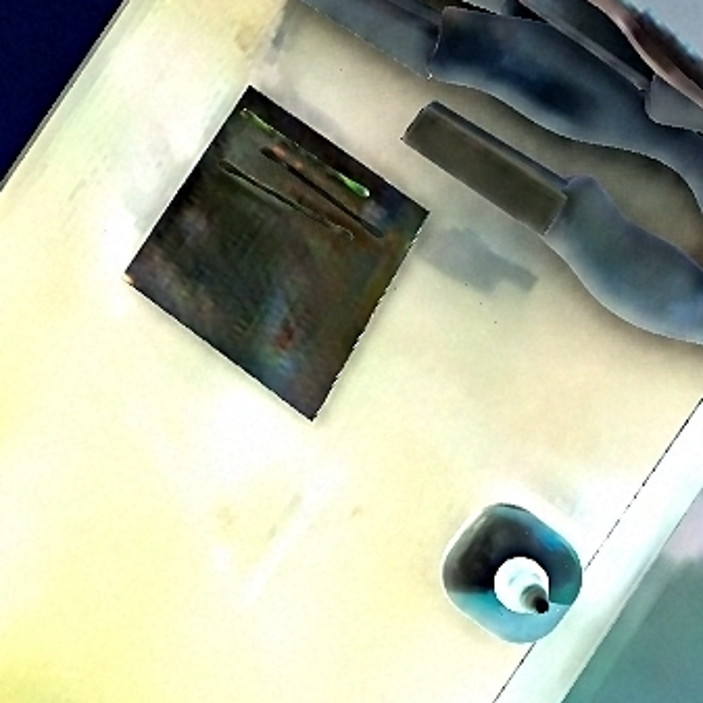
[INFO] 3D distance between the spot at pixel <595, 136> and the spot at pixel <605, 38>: 46 mm.
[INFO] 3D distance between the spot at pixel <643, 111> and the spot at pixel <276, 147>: 178 mm.
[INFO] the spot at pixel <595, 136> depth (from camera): 726 mm.
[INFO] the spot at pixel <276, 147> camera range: 763 mm.
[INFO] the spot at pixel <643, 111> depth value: 720 mm.
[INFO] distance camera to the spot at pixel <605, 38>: 703 mm.
